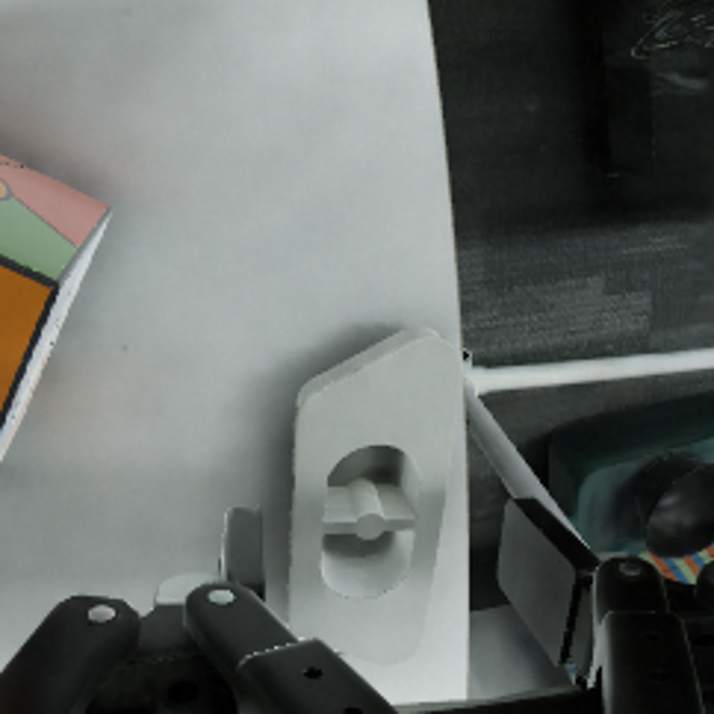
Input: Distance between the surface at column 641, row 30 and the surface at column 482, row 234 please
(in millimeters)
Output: Somewhere around 349 mm.
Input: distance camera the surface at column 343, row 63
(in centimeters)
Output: 14.8 cm or so.
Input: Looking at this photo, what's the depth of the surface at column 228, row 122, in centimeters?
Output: Roughly 14.8 cm.
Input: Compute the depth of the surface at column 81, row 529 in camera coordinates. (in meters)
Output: It's 0.179 m away.
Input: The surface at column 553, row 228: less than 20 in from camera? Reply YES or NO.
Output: NO
